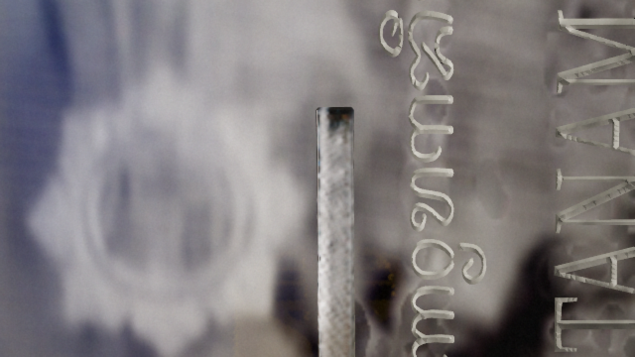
**Question:** Of the spot at pixel (62, 62) and the steel chisel at (329, 309), which one is farther from the camera?
**Answer:** I think the spot at pixel (62, 62).

**Question:** Give the 3D distance separating the spot at pixel (202, 258) and the steel chisel at (329, 309). Measure in millimeters.
**Answer:** It's about 35 mm.

**Question:** Let me know the depth of the spot at pixel (376, 294). Measure in millimeters.
**Answer:** 102 mm or so.

**Question:** Depth of the spot at pixel (105, 297) from the viewer? Measure in millimeters.
**Answer:** Somewhere near 103 mm.

**Question:** Work out how far the spot at pixel (281, 88) is from the camera's viewpoint. Measure in millimeters.
**Answer:** Depth: 100 mm.

**Question:** If I'm looking through this camera, how far away is the spot at pixel (158, 57)? Measure in millimeters.
**Answer:** It's roughly 100 mm from the lens.

